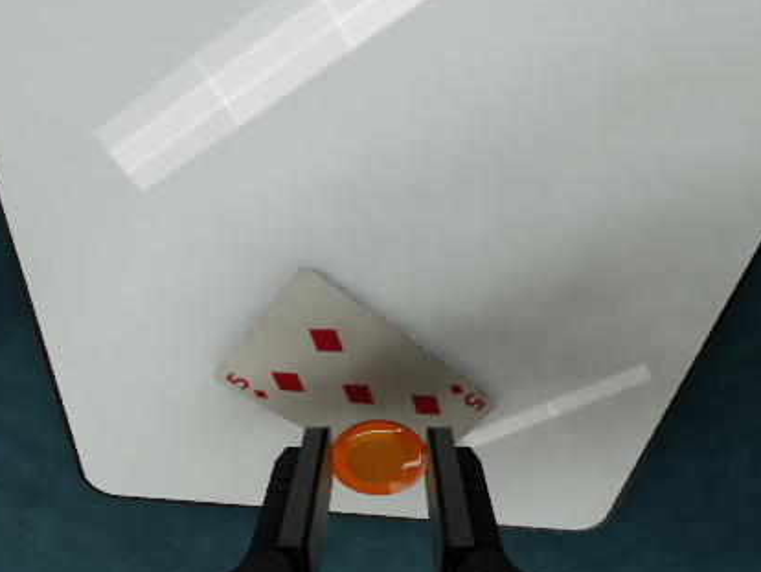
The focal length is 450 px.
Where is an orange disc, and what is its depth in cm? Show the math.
Location: (386, 468)
Edge pixels: (329, 457), (425, 457)
Apparent size = 425 - 329 = 96 px
Physical size: about 2.7 cm
Distance = focal length * physical size / apparent size = 450 * 2.7 / 96 = 12.7 cm
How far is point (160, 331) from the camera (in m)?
0.15
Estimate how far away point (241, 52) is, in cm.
11.0
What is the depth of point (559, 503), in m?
0.19
